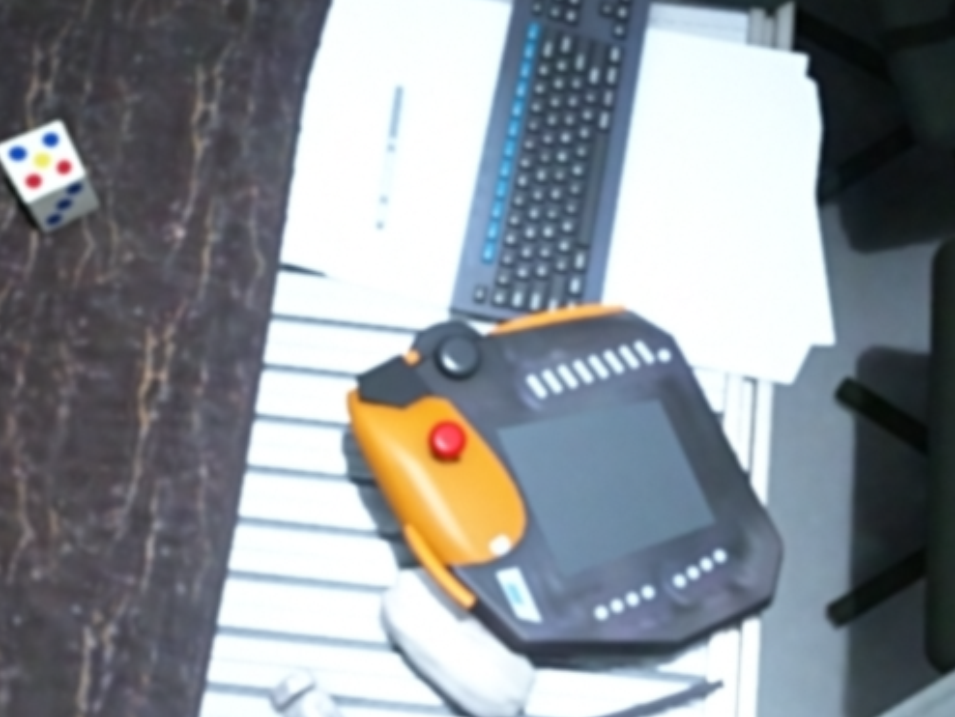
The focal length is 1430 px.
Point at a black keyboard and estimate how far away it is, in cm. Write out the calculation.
Position in the image: (557, 31)
Edge pixels: (489, 110), (630, 133)
Apparent span = sqrt((630 - 489)^2 + (133 - 110)^2) = 143 px
True span ≈ 12.3 cm
Distance from the camera = focal length * true span / apparent span = 1430 * 12.3 / 143 = 123.0 cm
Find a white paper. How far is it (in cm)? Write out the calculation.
Position in the image: (727, 292)
Edge pixels: (621, 190), (817, 222)
Apparent span = sqrt((817 - 621)^2 + (222 - 190)^2) = 199 px
True span ≈ 17.2 cm
Distance from the camera = focal length * true span / apparent span = 1430 * 17.2 / 199 = 123.6 cm
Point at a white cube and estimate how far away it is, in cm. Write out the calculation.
Position in the image: (51, 176)
Edge pixels: (27, 134), (69, 220)
Apparent span = sqrt((69 - 27)^2 + (220 - 134)^2) = 96 px
True span ≈ 7.6 cm
Distance from the camera = focal length * true span / apparent span = 1430 * 7.6 / 96 = 113.2 cm
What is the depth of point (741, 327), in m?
1.196
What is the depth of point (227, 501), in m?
1.132
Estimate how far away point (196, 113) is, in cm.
123.3
